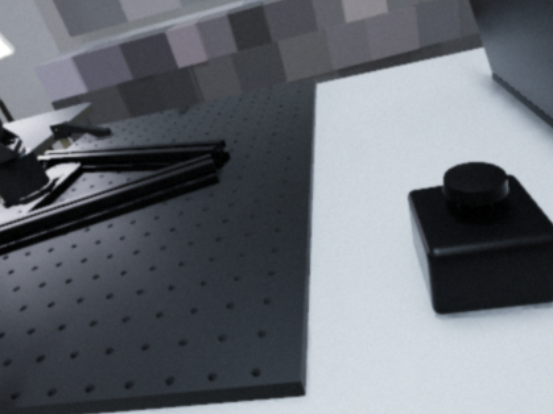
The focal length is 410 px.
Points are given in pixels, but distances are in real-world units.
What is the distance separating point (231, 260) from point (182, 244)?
0.226ft

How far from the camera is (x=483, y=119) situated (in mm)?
499

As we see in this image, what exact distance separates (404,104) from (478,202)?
1.277ft

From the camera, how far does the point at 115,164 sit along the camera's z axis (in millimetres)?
632

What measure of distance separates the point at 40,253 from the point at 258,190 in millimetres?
256

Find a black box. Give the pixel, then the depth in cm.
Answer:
(477, 205), 25.0 cm

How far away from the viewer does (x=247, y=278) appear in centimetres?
34.6

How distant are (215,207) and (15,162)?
29.2 cm

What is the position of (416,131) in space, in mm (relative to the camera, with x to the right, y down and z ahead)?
(183, -99, 520)

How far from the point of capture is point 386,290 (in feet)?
1.03

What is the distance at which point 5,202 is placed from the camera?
567mm

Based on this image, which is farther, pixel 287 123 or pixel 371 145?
pixel 287 123

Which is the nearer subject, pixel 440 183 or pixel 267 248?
pixel 267 248

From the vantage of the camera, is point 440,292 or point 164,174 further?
point 164,174

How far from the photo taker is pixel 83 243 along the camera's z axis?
471 mm

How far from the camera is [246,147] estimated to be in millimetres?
584

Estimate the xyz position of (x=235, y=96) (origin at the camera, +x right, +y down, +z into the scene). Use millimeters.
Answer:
(-82, -224, 817)

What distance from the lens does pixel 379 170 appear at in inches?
18.19
